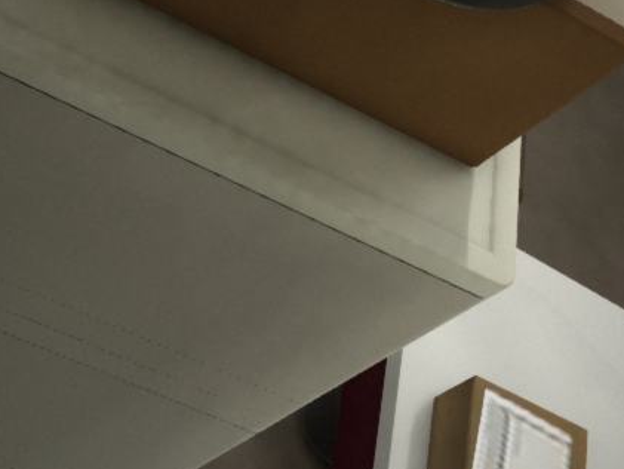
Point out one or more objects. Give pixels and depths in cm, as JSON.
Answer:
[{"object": "long carton", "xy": [457, 410], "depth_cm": 207.9}]

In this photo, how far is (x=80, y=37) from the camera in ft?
3.214

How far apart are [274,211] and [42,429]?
0.378 metres

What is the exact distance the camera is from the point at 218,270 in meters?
1.111

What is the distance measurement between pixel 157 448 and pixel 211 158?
1.307 feet

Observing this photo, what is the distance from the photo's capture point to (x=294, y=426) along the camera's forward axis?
297.5 centimetres

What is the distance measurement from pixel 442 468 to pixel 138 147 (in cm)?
112.5

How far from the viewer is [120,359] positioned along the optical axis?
1224 millimetres

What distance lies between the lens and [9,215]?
1082mm

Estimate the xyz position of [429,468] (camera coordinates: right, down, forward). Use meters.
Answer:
(0.140, 0.280, 2.077)

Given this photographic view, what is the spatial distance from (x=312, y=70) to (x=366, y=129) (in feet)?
0.187

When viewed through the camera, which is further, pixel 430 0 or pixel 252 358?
pixel 252 358

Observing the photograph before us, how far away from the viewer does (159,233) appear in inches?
42.58

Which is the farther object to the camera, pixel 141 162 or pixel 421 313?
pixel 421 313

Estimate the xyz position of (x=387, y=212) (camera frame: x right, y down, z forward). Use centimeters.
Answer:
(4.6, -1.3, 106.0)

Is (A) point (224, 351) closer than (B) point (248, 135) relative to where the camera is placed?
No

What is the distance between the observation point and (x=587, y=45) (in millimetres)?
1010

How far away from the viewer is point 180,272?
1117mm
